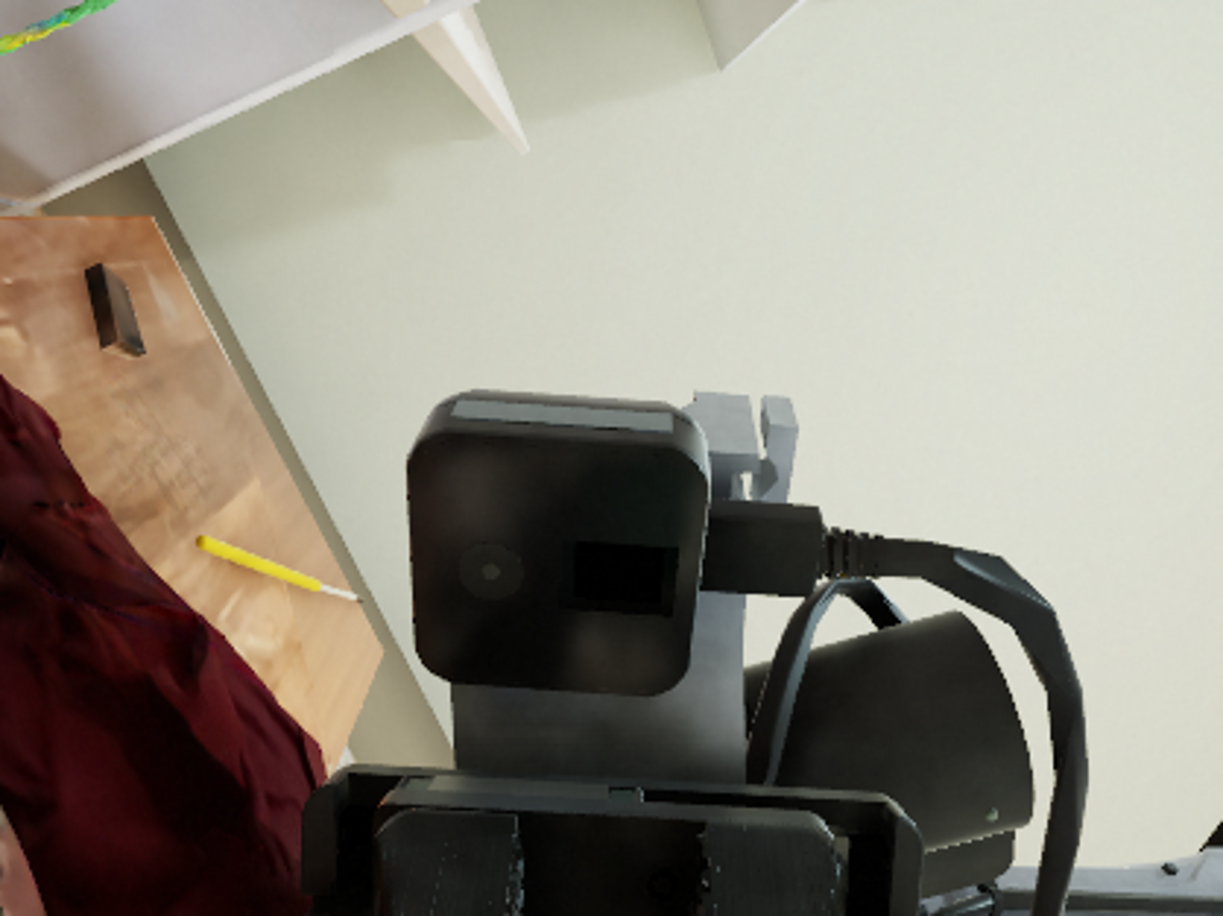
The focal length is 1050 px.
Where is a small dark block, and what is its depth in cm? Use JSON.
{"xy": [118, 338], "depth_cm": 54.9}
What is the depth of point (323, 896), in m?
0.176
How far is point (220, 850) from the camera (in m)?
0.451
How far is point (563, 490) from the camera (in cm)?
14.3
